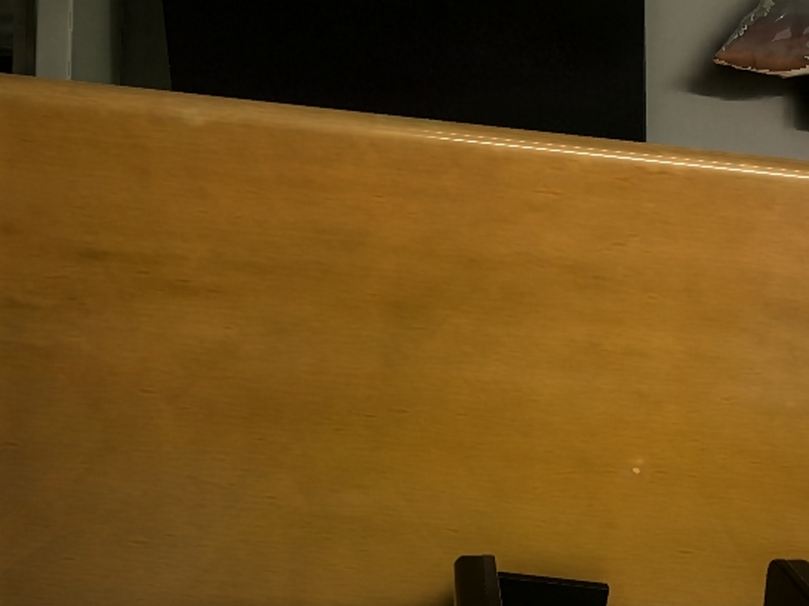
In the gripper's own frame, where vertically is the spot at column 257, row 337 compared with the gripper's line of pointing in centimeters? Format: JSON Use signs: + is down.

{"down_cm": -3.8}

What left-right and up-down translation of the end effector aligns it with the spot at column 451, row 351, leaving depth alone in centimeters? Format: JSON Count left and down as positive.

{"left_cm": 3.0, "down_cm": -3.4}

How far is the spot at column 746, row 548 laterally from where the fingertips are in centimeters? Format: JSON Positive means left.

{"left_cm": -3.7}

